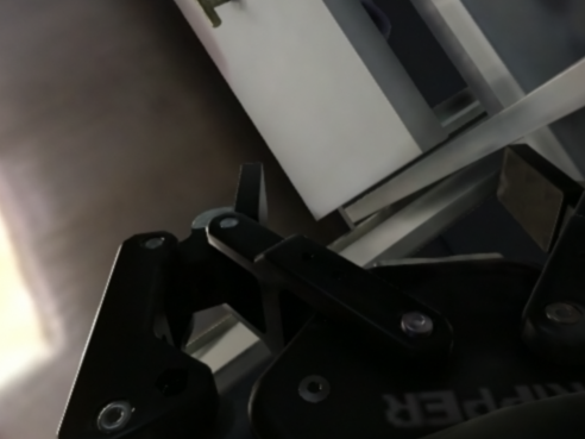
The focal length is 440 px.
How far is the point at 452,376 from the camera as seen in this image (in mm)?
73

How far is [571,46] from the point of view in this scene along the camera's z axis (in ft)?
0.786

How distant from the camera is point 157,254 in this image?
10.4 cm

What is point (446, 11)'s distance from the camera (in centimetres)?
24.1

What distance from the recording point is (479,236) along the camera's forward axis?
44.9cm

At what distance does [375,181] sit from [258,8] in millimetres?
166

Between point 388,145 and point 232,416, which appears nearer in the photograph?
point 232,416

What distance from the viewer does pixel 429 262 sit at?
0.325 ft

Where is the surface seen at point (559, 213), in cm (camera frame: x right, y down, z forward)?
(7.6, -0.2, 12.4)

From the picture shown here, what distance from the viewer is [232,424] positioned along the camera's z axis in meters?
0.075

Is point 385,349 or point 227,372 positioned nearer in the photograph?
point 385,349

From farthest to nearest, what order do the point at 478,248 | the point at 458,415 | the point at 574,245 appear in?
1. the point at 478,248
2. the point at 574,245
3. the point at 458,415

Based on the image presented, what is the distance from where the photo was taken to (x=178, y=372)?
0.249 ft

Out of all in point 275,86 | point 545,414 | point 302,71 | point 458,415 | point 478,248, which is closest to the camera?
point 545,414

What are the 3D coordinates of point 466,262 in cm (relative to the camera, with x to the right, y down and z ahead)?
(3.9, 1.0, 9.7)

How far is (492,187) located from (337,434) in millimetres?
249

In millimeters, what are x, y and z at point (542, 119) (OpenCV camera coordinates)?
(131, -52, 227)

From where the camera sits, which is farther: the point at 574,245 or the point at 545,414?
the point at 574,245

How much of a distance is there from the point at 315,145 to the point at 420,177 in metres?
0.099

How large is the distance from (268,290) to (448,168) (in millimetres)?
250

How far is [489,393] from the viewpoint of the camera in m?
0.070

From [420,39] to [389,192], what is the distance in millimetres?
267

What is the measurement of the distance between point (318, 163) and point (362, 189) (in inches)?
2.58
